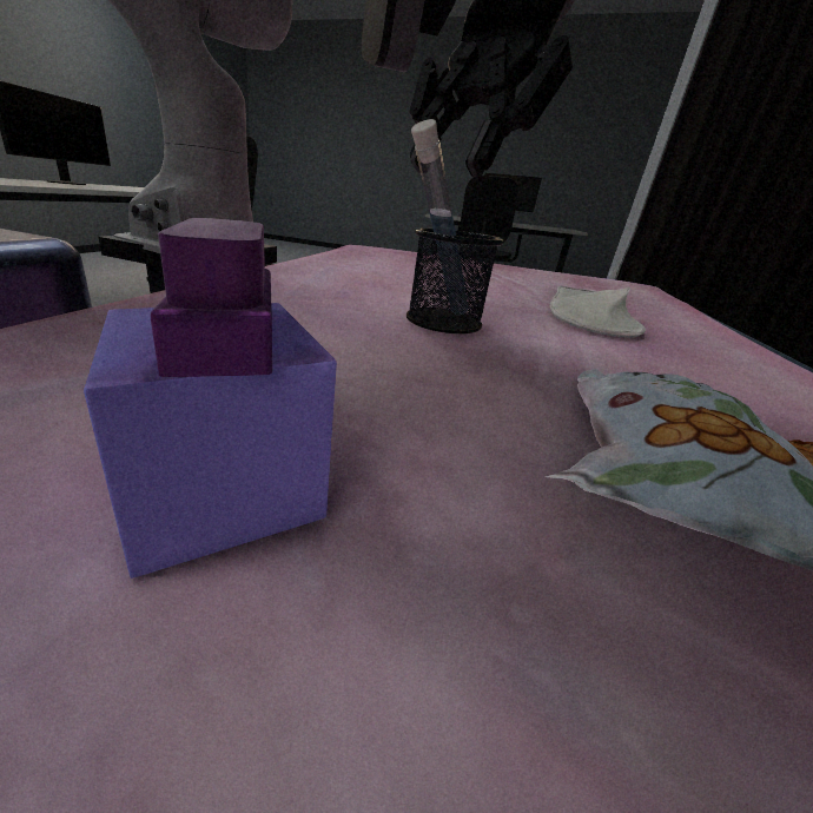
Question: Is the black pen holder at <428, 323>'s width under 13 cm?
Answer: yes

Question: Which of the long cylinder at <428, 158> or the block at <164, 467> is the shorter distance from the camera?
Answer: the block

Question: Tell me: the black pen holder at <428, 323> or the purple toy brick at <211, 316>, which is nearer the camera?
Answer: the purple toy brick

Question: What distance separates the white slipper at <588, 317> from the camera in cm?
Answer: 45.0 cm

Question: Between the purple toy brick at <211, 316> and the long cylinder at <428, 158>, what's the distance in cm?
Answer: 26.9 cm

